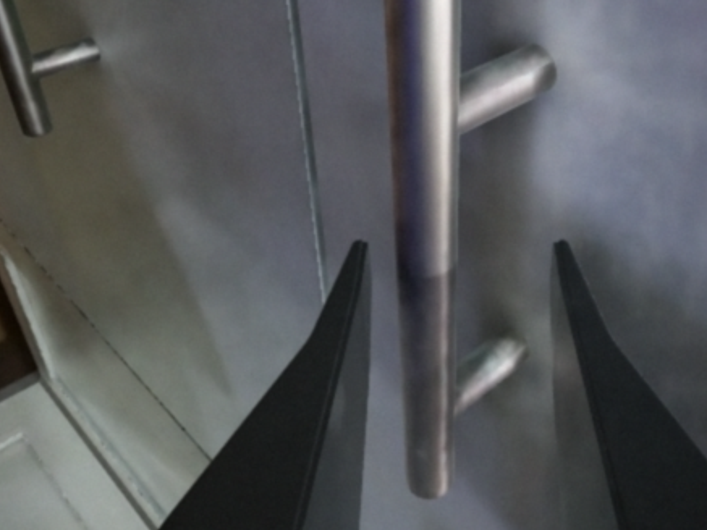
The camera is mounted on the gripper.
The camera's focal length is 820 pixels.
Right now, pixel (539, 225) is 21 mm from the gripper tips.
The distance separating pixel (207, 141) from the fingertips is 154 mm.
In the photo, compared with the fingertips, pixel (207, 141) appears higher.
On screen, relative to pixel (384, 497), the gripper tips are higher.
